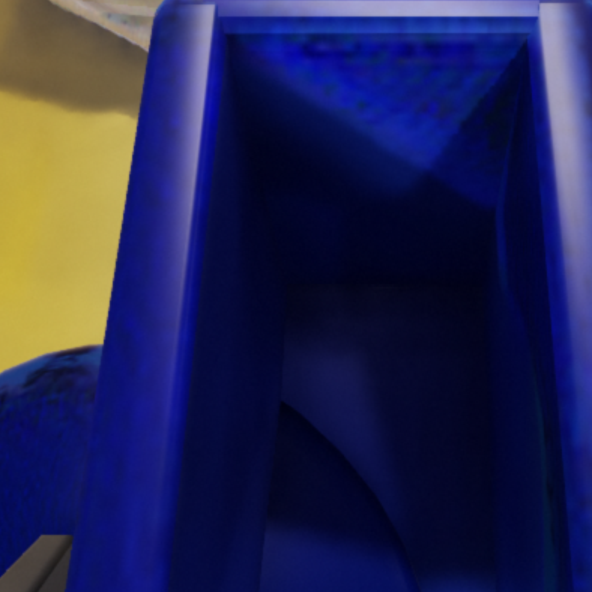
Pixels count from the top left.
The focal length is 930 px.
What's the distance to the spot at (134, 353) from the camera position? Use m. Reply in plain English. It's 0.113 m away.
Range to the spot at (468, 143)? Use m. Reply in plain English. I'd estimate 0.156 m.
The spot at (202, 359) closer than the spot at (248, 182)? True or false? True.
need distance the spot at (468, 143) to the spot at (556, 193)
Use m. Reply in plain English. Around 0.041 m.
Can you tell me whether the spot at (525, 182) or the spot at (181, 477) is closer to the camera? Reply in plain English. The spot at (181, 477), by the look of it.
How far apart are the spot at (202, 359) and the spot at (248, 182) in real space, point to point? Use m. Reply in plain English. Straight line: 0.045 m.
How far is the spot at (556, 193) from where the picture was taken? Use m. Reply in plain English. The camera is 0.117 m from the spot at (556, 193).
The spot at (181, 477) from the spot at (525, 182), distance? Use m. Reply in plain English. 0.065 m or so.
